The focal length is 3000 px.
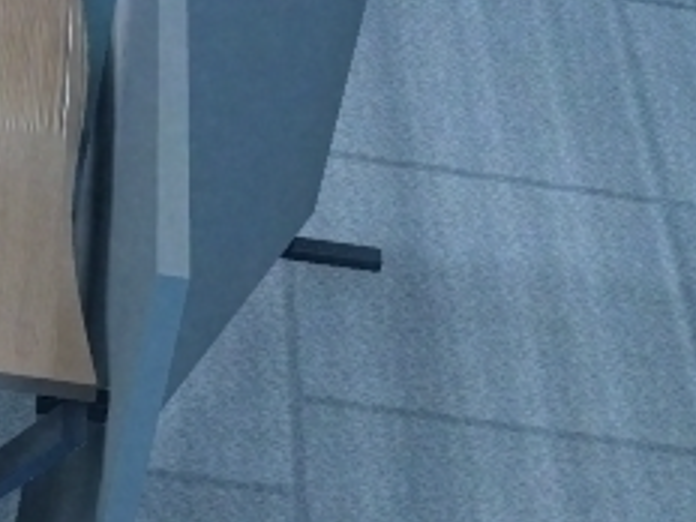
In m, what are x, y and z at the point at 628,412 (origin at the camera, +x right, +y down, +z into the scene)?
(0.322, 0.174, 3.503)

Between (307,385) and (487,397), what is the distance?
21.3cm

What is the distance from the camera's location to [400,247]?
3673 mm

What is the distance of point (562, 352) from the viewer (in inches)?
140.54

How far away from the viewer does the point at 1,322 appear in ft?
6.61

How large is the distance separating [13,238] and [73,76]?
22.1 cm

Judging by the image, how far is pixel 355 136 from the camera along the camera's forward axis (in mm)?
3849

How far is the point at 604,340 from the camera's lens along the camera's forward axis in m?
3.61

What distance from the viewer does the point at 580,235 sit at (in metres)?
3.77

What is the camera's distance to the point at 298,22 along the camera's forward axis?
3.17 m

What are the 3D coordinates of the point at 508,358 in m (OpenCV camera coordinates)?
(0.187, 0.114, 3.538)

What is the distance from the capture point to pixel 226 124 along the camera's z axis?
3.05 meters

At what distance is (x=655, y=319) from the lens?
3.66m

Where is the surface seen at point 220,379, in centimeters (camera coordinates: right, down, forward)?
(-14.4, 13.4, 339.2)
